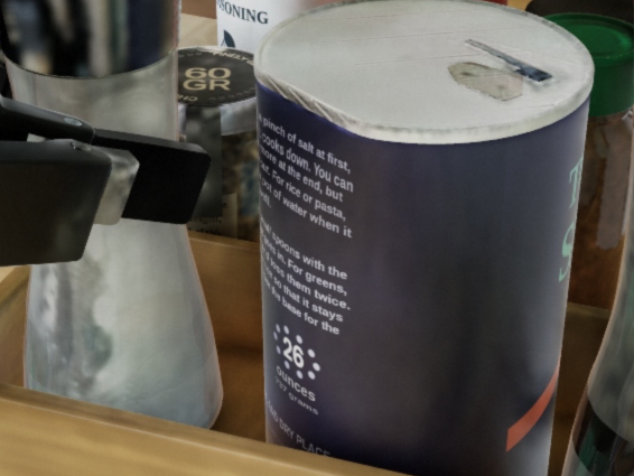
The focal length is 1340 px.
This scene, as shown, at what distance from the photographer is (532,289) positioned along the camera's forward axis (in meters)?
0.34

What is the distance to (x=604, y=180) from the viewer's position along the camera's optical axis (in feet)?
1.36

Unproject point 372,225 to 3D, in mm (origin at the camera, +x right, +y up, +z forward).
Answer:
(13, 3, 317)

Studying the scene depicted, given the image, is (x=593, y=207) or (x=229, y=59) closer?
(x=593, y=207)

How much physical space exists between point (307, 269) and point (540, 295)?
6.0 cm

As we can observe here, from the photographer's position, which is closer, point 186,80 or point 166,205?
point 166,205

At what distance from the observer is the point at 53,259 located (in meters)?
0.32

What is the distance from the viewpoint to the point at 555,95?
31.9 cm

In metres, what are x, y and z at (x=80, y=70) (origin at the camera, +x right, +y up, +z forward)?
(-0.060, 0.043, 0.344)

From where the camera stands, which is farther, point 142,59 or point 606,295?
point 606,295

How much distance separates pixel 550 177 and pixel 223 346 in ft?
0.59

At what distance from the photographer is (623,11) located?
45.7 cm

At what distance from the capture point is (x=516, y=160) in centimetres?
31.1

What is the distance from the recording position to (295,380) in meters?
0.36

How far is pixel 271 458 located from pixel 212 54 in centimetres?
17.3

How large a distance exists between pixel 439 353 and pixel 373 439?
3.3 centimetres

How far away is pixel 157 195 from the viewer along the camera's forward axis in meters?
0.36
